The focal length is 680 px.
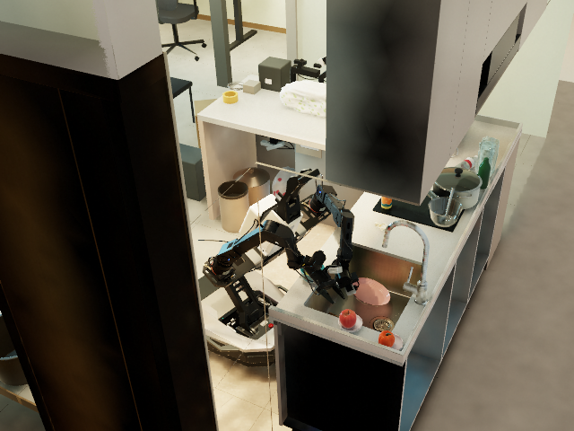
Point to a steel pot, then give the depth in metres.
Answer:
(470, 200), 3.441 metres

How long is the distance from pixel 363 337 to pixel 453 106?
1018mm

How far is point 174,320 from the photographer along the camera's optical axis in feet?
7.410

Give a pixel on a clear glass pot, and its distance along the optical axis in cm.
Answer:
(441, 220), 330.4 cm

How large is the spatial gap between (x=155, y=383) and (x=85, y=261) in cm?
53.0

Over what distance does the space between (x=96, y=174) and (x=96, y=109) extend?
22.6 centimetres

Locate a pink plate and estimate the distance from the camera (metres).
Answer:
(380,296), 3.233 metres

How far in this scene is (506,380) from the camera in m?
3.639

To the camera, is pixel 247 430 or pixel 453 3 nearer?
pixel 453 3

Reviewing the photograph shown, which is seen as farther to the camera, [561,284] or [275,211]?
[561,284]

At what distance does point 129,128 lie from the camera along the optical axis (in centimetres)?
179.5

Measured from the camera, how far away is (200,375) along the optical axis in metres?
2.534

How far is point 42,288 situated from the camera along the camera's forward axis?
2.451 meters

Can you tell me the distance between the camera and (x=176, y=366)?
2.351 m

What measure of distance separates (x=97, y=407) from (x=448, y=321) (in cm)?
198.6

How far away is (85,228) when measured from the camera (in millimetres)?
2117

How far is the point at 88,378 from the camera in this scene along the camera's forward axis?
2661mm

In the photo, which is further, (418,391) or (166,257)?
(418,391)

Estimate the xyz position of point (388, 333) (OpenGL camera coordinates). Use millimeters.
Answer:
(403, -467, -2698)

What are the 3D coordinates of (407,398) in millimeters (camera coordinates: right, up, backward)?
(601, -909, -3394)
